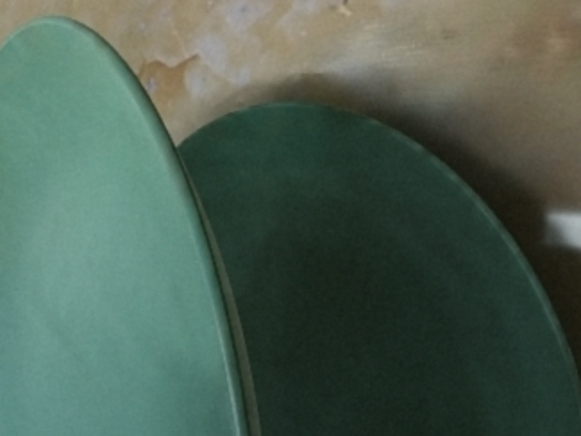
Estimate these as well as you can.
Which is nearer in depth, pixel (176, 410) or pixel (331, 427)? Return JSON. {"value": "pixel (176, 410)"}
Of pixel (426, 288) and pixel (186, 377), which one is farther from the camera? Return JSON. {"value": "pixel (426, 288)"}
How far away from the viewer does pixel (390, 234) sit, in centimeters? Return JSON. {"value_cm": 17.1}
